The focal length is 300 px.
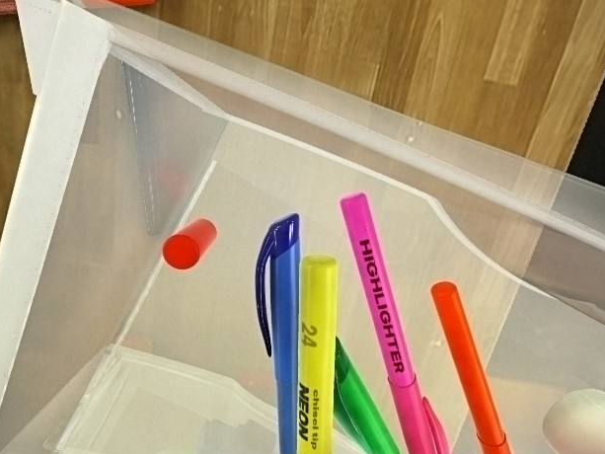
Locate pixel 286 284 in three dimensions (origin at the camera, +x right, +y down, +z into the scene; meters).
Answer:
(-0.006, 0.020, 0.098)

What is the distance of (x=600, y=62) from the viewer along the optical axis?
236mm

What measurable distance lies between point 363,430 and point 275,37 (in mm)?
245

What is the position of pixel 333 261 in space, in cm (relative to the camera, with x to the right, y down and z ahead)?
(0.7, 0.8, 6.7)

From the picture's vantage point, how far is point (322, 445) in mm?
74

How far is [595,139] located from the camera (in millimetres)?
1019

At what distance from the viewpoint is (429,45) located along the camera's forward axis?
0.23m

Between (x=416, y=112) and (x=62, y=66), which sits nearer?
(x=62, y=66)

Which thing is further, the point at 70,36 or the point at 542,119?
the point at 542,119

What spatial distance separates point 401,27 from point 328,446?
0.26m

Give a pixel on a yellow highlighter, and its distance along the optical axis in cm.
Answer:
(320, 319), 6.7 cm

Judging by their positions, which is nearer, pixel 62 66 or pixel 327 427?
pixel 62 66

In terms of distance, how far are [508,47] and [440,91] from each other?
0.06m

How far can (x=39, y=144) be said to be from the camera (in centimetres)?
3.2

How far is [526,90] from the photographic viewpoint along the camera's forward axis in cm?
23.7

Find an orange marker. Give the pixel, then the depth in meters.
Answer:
(451, 300), 0.103 meters

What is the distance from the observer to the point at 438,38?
0.740 ft

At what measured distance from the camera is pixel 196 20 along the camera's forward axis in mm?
214

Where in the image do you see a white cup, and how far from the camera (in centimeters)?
(581, 420), 11.7 centimeters

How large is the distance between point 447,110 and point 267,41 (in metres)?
0.15
